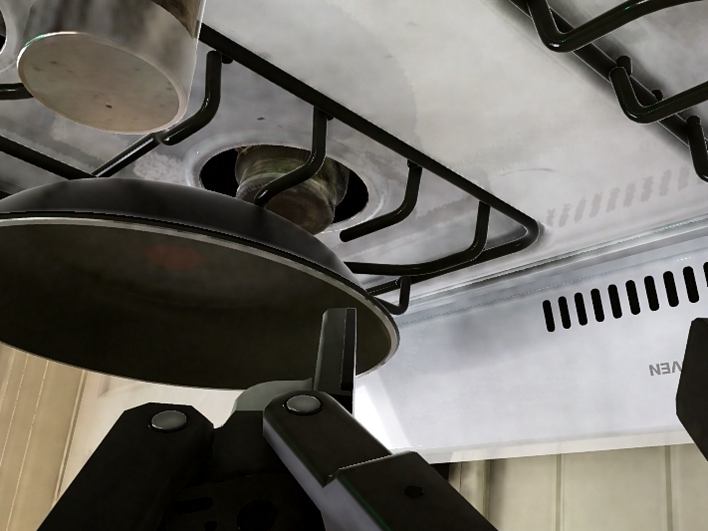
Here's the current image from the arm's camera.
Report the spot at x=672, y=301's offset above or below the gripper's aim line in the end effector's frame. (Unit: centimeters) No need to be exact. 10 centimetres down
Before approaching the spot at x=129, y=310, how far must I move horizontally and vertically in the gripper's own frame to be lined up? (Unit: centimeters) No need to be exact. 19 centimetres left, 15 centimetres down
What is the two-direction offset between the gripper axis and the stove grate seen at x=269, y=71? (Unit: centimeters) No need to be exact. 7 centimetres left, 3 centimetres up
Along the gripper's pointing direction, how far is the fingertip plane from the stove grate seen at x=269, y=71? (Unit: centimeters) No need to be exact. 21 centimetres
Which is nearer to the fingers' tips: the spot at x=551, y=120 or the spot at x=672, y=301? the spot at x=551, y=120
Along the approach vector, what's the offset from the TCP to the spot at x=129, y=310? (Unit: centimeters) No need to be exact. 35 centimetres
